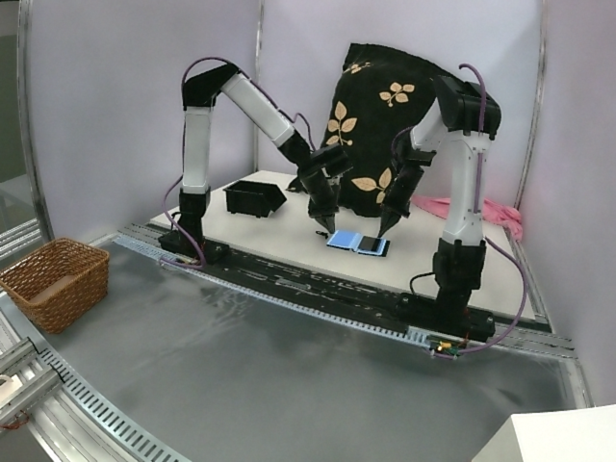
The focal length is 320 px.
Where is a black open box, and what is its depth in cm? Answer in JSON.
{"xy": [237, 193], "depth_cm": 98.5}
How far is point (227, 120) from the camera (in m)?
1.247
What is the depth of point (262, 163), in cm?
152.4
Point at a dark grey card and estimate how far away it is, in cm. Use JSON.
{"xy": [372, 245], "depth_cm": 83.7}
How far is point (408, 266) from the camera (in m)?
0.769
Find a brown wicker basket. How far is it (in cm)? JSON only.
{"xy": [84, 288], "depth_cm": 49.6}
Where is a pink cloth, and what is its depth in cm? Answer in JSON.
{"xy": [500, 216], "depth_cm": 106.9}
